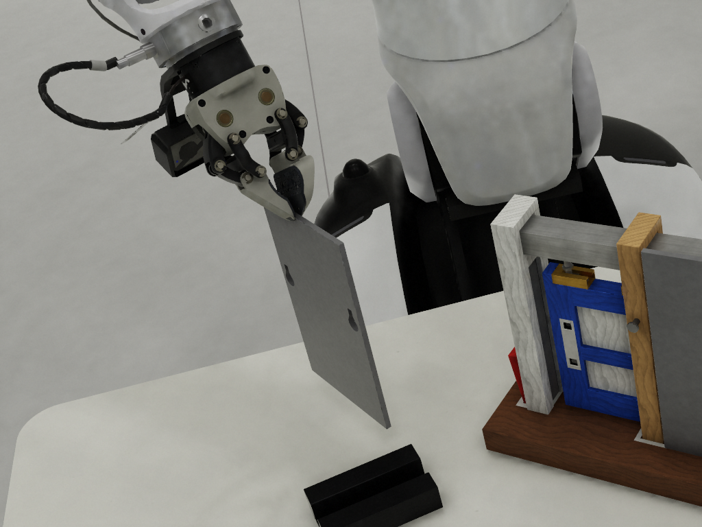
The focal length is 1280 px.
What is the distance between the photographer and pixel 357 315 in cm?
101.7

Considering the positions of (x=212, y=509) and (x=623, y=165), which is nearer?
(x=212, y=509)

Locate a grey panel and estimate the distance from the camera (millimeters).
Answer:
[325,260], 1015 millimeters

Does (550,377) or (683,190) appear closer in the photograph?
(550,377)

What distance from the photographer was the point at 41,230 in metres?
2.863

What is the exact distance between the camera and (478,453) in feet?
3.610

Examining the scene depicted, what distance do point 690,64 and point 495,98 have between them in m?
1.554

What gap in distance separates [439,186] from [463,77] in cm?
17.8

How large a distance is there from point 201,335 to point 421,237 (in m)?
0.539

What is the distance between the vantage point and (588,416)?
1067mm

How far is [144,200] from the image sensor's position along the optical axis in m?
2.867

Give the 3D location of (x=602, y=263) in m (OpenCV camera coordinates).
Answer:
(0.188, 0.000, 0.957)

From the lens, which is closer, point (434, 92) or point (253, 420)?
point (253, 420)

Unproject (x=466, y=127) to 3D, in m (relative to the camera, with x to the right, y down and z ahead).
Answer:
(0.128, -0.150, 1.415)

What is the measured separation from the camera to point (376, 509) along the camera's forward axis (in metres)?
1.040

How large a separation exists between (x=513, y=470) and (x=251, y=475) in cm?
23.7

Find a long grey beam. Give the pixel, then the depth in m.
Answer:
(533, 237), 0.980 m

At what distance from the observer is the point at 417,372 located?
1.206m

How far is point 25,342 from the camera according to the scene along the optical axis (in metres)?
2.514
